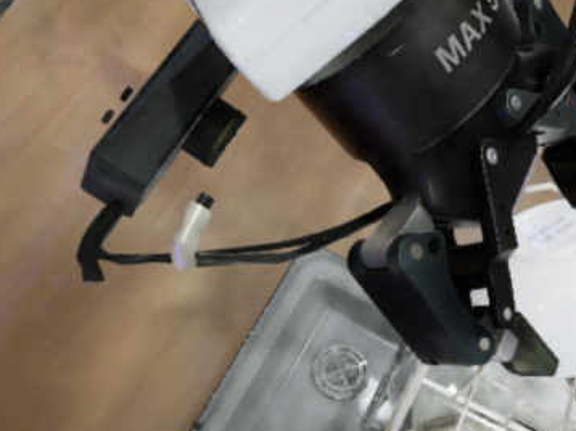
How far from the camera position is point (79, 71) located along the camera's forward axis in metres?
1.333

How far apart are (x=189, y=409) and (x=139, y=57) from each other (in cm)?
66.8

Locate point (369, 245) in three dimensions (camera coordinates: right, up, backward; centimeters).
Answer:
(2.7, -1.0, -22.3)

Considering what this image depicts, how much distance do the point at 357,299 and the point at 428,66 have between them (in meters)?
0.723

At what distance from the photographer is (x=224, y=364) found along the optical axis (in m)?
1.086

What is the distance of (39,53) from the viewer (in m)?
1.346

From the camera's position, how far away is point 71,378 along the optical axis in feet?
3.503

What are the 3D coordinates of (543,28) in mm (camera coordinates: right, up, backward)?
(102, 74, -272)

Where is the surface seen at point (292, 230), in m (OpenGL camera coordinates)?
(0.010, -0.030, -1.203)

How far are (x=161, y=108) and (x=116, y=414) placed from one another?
89.2 centimetres

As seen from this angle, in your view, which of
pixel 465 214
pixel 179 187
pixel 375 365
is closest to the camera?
pixel 465 214

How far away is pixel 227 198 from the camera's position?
1.226m

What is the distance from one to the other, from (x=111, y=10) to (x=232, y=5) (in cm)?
133.2

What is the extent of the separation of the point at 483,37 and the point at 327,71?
0.048m

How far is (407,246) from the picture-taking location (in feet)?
0.693

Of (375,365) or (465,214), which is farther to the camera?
(375,365)

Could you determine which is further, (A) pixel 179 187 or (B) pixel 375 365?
(A) pixel 179 187

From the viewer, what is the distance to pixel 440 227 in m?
0.259

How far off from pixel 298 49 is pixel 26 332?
1056mm

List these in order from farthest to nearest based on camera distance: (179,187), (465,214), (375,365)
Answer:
(179,187) > (375,365) > (465,214)

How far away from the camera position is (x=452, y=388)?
27.80 inches

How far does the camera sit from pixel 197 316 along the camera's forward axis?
3.683 ft
